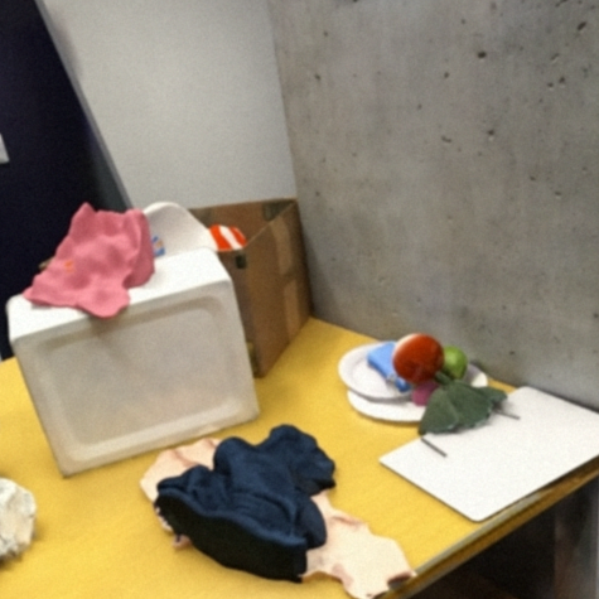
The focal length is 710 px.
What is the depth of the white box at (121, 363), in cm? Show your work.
Physical size ≈ 36.1 cm
Edges: (27, 390), (243, 330)
Apparent size = sqrt((243 - 27)^2 + (390 - 330)^2) = 224 px
Distance = focal length * physical size / apparent size = 710 * 36.1 / 224 = 114.4 cm
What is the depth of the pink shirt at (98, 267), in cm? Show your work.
Physical size ≈ 19.2 cm
Edges: (72, 308), (137, 209)
Apparent size = sqrt((137 - 72)^2 + (308 - 209)^2) = 118 px
Distance = focal length * physical size / apparent size = 710 * 19.2 / 118 = 115.5 cm
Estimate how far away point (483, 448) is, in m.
1.025
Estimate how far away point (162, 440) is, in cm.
122.6
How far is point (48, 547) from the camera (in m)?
1.046
